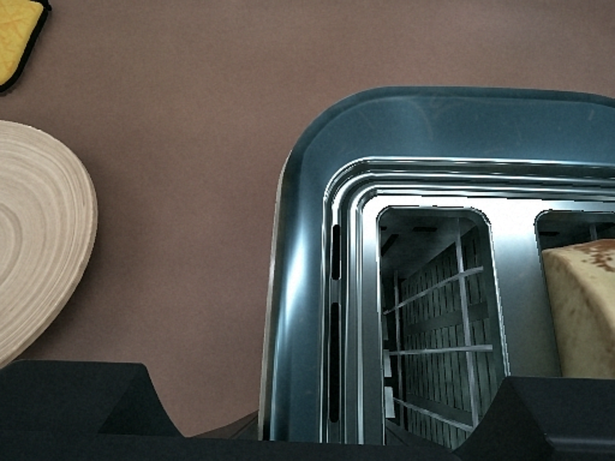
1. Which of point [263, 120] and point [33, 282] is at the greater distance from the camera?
point [263, 120]
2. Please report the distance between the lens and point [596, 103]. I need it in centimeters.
14.4 cm
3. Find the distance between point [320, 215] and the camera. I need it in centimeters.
12.6 cm
